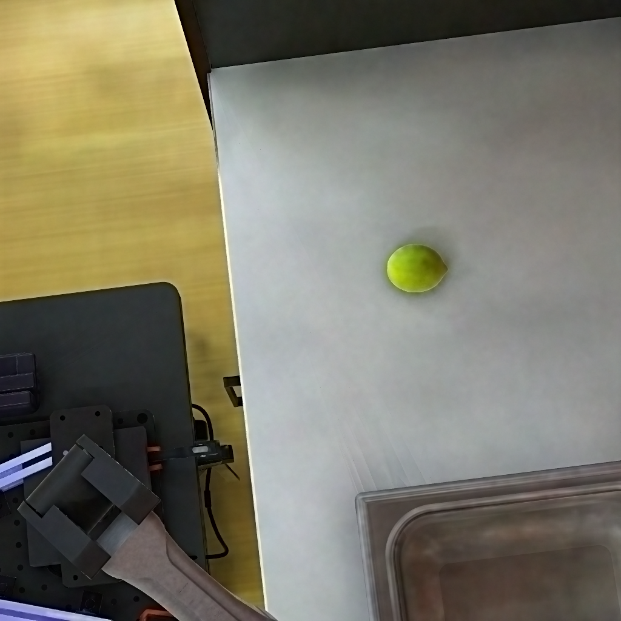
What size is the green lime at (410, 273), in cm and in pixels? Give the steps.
Actual size ≈ 5.9 cm
Edges: (397, 287), (434, 249)
Size in pixels = sqrt((434 - 397)^2 + (287 - 249)^2) = 53 px
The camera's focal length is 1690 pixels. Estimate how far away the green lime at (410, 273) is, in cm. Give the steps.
Distance from the camera = focal length * actual size / size in pixels = 1690 * 5.9 / 53 = 188.1 cm
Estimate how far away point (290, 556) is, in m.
1.85
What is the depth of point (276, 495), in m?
1.86
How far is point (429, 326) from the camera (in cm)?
190.1
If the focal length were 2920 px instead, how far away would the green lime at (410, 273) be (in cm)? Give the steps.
Distance from the camera = focal length * actual size / size in pixels = 2920 * 5.9 / 53 = 325.1 cm
